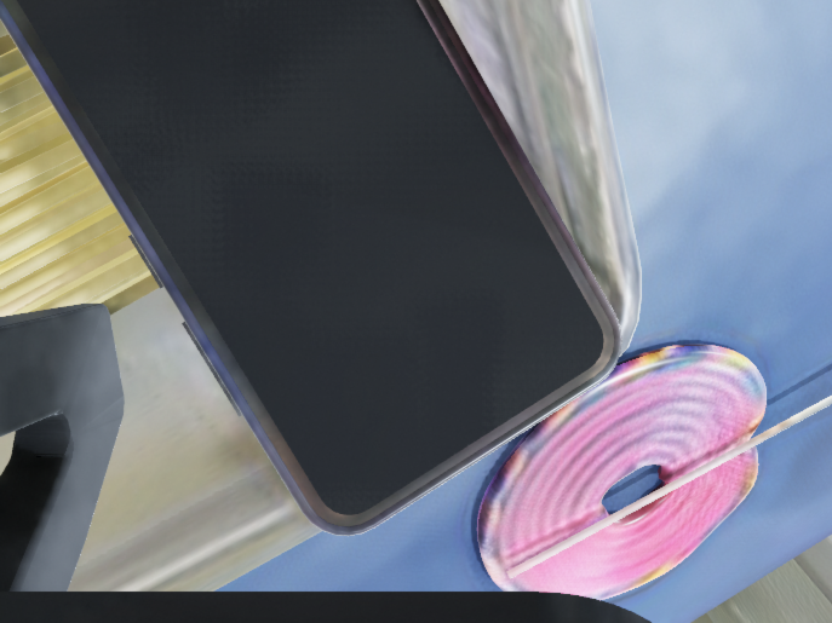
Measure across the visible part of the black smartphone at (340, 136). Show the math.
Actual size: about 7.9 cm
Opposite edges: (140, 255), (472, 58)
Size in pixels = sqrt((472 - 140)^2 + (255 - 58)^2) = 386 px
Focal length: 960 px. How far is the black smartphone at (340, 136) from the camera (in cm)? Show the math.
Depth = focal length * actual size / size in pixels = 960 * 7.9 / 386 = 19.6 cm
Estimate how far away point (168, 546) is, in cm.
21.1
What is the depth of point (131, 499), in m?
0.22
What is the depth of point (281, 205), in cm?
19.3
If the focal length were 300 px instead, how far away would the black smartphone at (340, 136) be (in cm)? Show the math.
Depth = focal length * actual size / size in pixels = 300 * 7.9 / 386 = 6.1 cm
